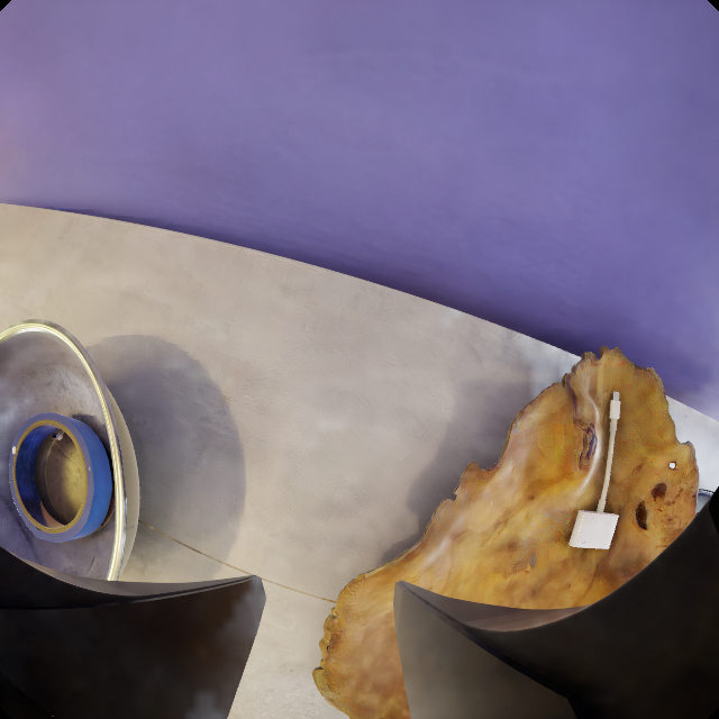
- the blue masking tape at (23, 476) distance along gripper axis: 7 cm.
- which closer to hand, the spot at (7, 408) or the white adapter: The white adapter.
- fingertips → the spot at (265, 67): 22 cm.
- TCP correction for the spot at (11, 276): Left by 38 cm, up by 13 cm.
- tool tip to the spot at (11, 276) along axis: 18 cm.
- lateral gap from the gripper to the blue masking tape: Left by 25 cm.
